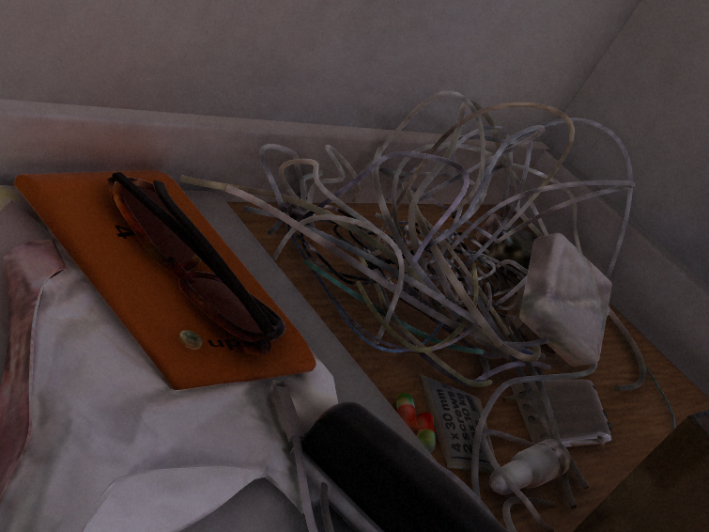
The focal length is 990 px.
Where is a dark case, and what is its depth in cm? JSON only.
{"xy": [403, 503], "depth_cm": 44.4}
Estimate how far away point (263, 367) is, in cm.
50.6
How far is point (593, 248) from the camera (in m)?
0.815
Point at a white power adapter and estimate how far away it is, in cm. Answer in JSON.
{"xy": [566, 306], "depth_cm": 66.9}
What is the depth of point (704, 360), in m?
0.755
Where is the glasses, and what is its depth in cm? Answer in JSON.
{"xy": [182, 246], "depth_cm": 54.0}
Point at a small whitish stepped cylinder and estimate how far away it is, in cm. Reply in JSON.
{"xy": [545, 454], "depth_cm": 56.4}
